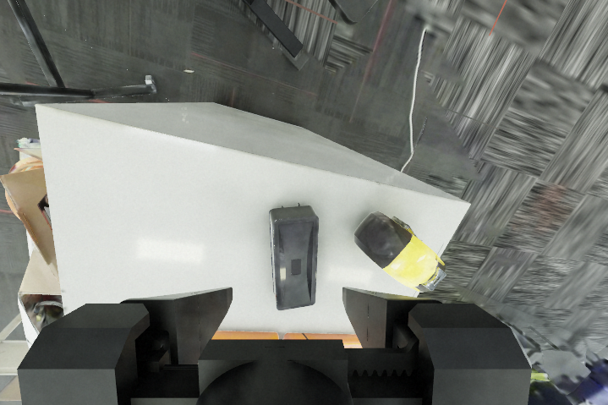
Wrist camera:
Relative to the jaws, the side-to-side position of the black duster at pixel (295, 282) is 0.2 inches right.
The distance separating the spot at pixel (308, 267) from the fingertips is 3.2 inches.
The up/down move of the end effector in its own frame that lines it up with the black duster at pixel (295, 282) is 1.1 inches down.
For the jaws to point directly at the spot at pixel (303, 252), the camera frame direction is up.
